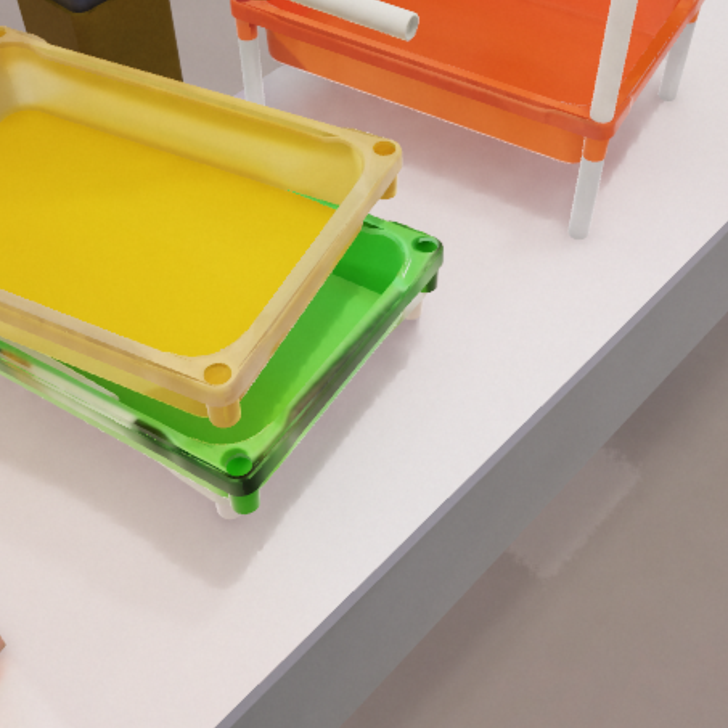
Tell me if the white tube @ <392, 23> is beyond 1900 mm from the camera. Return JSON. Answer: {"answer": false}
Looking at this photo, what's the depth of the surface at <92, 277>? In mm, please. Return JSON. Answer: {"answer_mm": 901}
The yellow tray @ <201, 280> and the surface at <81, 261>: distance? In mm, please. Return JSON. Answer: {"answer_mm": 111}
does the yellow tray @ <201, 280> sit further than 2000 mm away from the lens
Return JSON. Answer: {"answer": false}
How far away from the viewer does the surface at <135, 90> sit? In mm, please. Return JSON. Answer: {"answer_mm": 969}
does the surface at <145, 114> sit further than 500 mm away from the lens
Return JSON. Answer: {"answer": true}
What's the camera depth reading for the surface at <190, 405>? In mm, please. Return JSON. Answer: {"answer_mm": 793}
